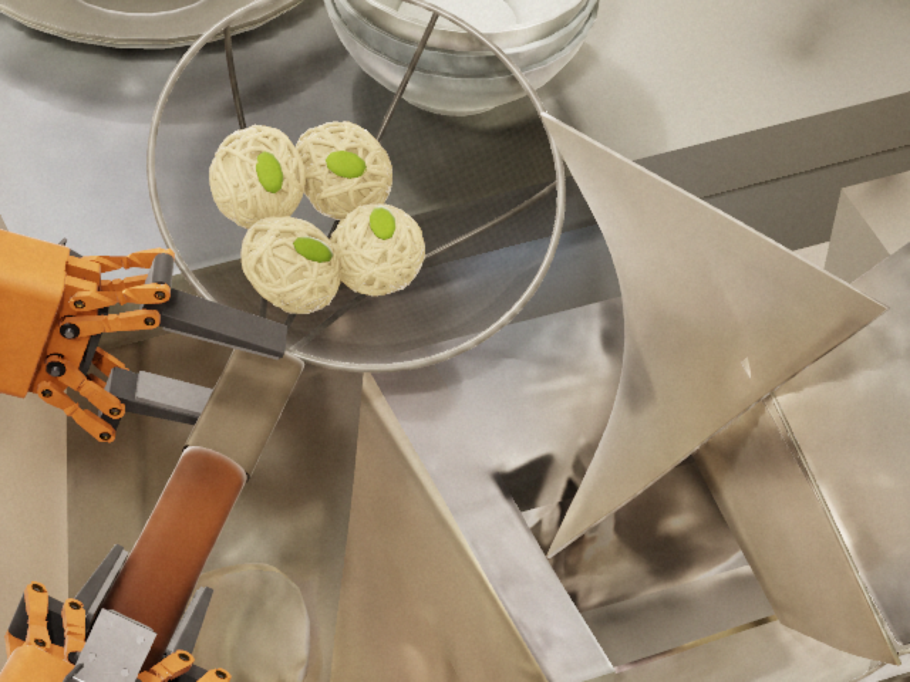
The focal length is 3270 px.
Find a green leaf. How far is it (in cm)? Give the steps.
Position in the image: (339, 161)
Opposite edges: (327, 164), (366, 164)
Apparent span = 366 - 327 = 39 px
Actual span ≈ 2.2 cm
Depth = focal length · actual span / apparent span = 3270 · 2.2 / 39 = 184.5 cm
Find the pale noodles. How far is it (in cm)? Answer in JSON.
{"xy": [313, 141], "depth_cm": 181.0}
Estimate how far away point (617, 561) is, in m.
1.839
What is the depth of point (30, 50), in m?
2.010
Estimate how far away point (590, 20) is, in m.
1.962
